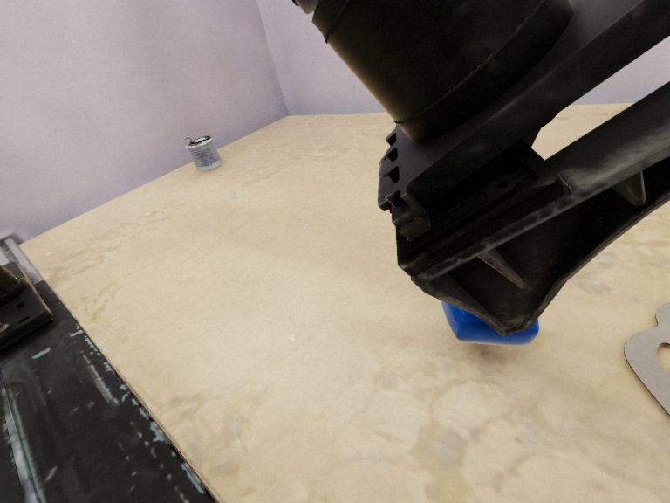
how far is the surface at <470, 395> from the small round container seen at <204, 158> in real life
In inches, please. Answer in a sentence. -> Taking depth into account, the small round container seen at <204, 158> and the surface at <470, 395> are 24.5 in apart.
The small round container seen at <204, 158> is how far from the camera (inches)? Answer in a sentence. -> Along the camera's viewing axis, the small round container seen at <204, 158> is 23.5 in out.
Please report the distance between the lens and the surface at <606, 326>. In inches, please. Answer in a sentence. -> In camera coordinates, the surface at <606, 326> has a depth of 7.3 in.
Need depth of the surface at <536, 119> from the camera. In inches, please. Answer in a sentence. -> The distance from the camera to the surface at <536, 119> is 2.9 in.
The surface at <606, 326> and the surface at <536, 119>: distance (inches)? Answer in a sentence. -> A string stretched from the surface at <606, 326> to the surface at <536, 119> would measure 7.3 in.
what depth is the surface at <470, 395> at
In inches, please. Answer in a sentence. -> The surface at <470, 395> has a depth from the camera of 6.7 in.
